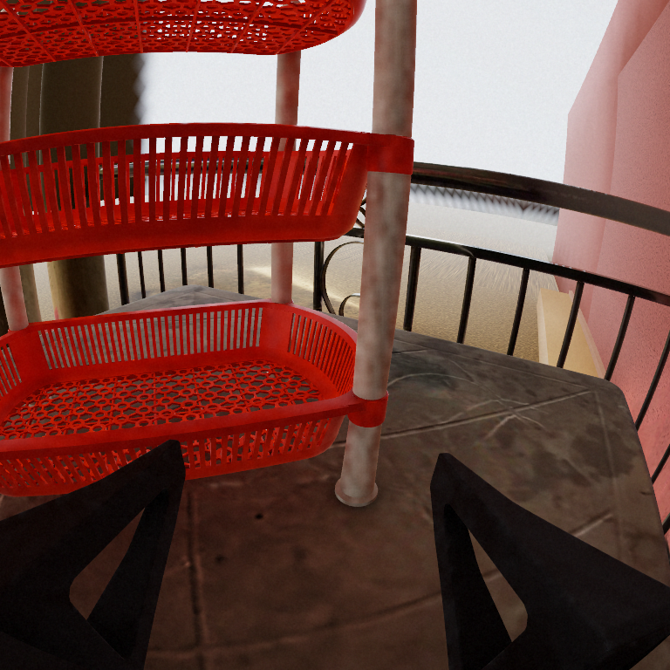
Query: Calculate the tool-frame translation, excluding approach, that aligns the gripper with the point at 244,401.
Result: 0.067 m to the left, 0.122 m down
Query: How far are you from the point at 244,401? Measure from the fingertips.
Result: 0.246 m
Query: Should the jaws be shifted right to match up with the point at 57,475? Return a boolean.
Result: false
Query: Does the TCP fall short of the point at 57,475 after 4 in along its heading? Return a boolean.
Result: false
